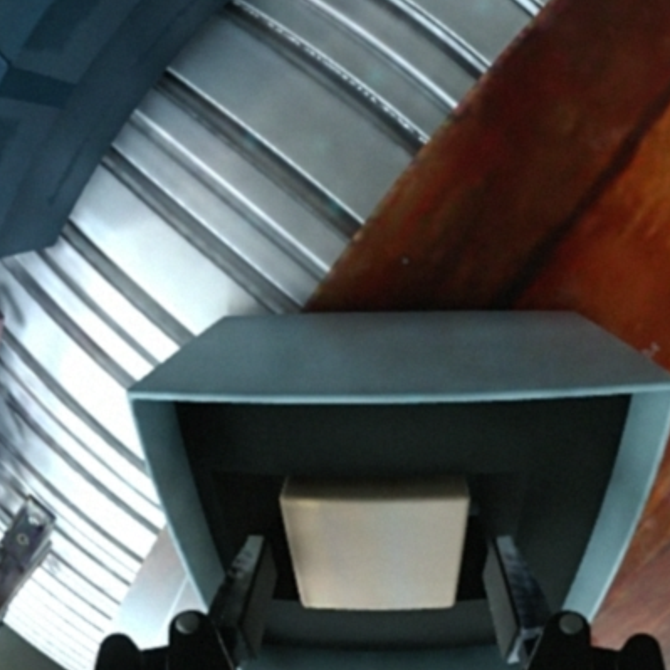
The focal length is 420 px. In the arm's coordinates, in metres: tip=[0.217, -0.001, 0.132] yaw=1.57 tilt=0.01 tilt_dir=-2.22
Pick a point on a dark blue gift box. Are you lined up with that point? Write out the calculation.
Dark blue gift box: at (111, 93)
Where the gripper would land: (381, 461)
Gap right in the picture ≈ -0.098 m
Gap up in the picture ≈ 0.158 m
Picture right, in the arm's axes = (cos(yaw), sin(yaw)) = (cos(1.57), sin(1.57)) = (0.001, 1.000)
Picture up, in the arm's axes = (-sin(yaw), cos(yaw)) = (-1.000, 0.001)
Move = gap right × picture right + gap up × picture up = -0.098 × (0.001, 1.000) + 0.158 × (-1.000, 0.001) = (-0.158, -0.098) m
Target = tip + move = (0.217, -0.001) + (-0.158, -0.098) = (0.059, -0.099) m
Length of the move = √((-0.158)² + (-0.098)²) = 0.186 m
Lined up (within 0.02 m)? 0.186 ≥ 0.02, so no
